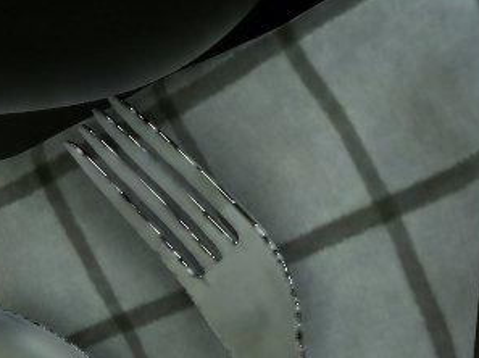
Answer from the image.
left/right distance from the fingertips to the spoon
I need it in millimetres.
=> 48 mm to the left
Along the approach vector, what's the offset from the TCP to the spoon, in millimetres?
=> 117 mm
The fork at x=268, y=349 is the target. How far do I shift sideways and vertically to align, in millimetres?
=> 12 mm to the right; 52 mm down
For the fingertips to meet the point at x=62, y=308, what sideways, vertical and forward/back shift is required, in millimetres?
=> 35 mm to the left; 64 mm down; 123 mm forward
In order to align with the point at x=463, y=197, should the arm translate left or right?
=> right
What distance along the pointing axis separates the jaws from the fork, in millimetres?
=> 80 mm
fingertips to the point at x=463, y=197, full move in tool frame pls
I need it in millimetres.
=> 47 mm to the right; 22 mm down; 82 mm forward
